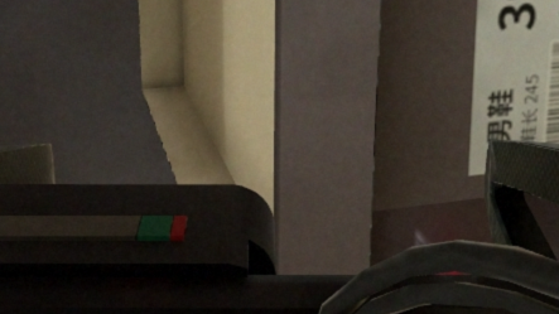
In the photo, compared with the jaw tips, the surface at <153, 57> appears higher.
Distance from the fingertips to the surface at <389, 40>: 0.120 m.
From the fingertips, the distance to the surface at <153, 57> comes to 0.384 m.
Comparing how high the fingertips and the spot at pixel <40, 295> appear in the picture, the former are higher.
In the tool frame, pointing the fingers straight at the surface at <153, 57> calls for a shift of 0.074 m left and 0.087 m down.
